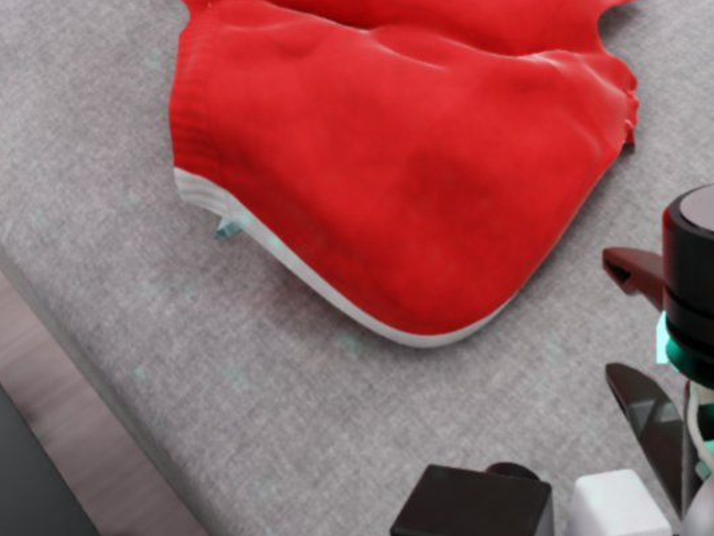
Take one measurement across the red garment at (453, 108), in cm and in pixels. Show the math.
True size ≈ 21.8 cm
Edge pixels: (168, 108), (637, 108)
Size in the image = 637 - 168 = 469 px
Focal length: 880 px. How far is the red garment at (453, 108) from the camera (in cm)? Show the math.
Distance = focal length · true size / size in the image = 880 · 21.8 / 469 = 40.9 cm
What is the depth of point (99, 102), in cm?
49.3
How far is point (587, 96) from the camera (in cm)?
38.9
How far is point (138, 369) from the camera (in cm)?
42.4
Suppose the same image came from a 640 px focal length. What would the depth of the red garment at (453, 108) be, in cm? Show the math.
Distance = focal length · true size / size in the image = 640 · 21.8 / 469 = 29.7 cm
